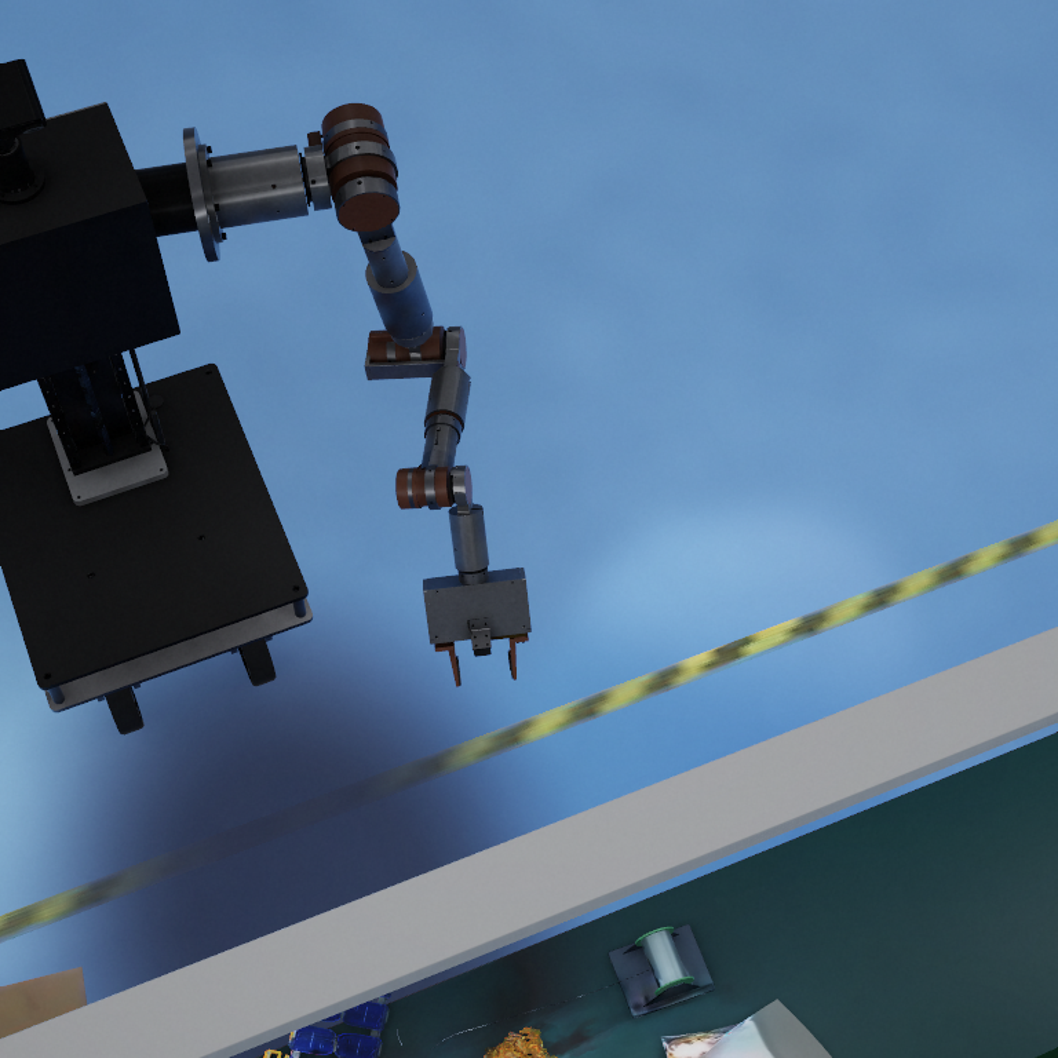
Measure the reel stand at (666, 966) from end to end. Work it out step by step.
Actual span: about 11.4 cm
Endpoints: (620, 984), (701, 953)
Span in the image = sqrt((701 - 620)^2 + (984 - 953)^2) = 87 px
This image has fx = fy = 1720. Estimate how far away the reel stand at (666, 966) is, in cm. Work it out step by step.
Depth = focal length * actual span / span in the image = 1720 * 11.4 / 87 = 225.4 cm
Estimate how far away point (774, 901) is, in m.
2.277
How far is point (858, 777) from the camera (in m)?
1.393
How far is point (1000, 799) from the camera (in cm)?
235.6
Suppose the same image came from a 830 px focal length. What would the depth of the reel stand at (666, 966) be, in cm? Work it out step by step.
Depth = focal length * actual span / span in the image = 830 * 11.4 / 87 = 108.8 cm
